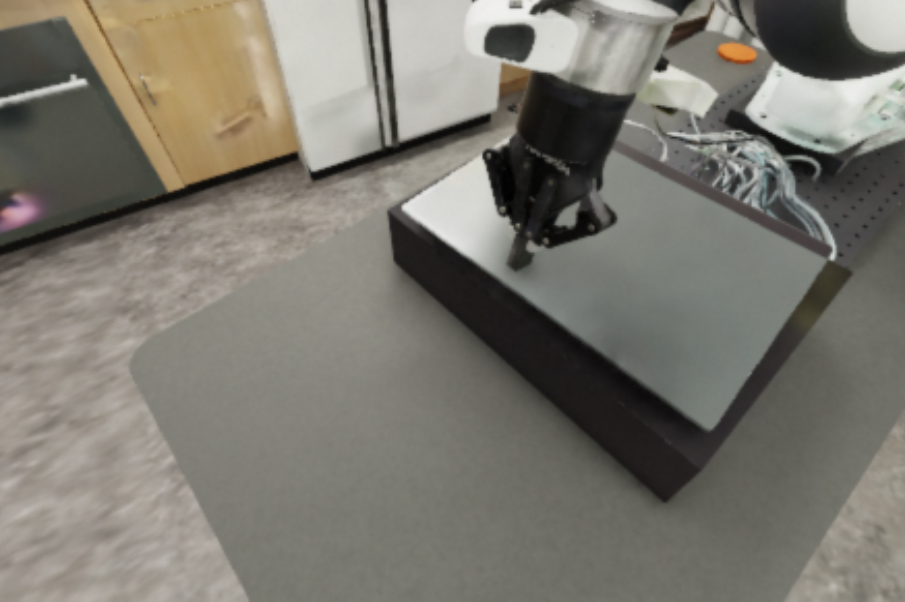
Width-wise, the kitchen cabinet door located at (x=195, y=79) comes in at 448 millimeters.
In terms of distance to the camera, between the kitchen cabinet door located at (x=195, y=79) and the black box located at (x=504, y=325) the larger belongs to the kitchen cabinet door.
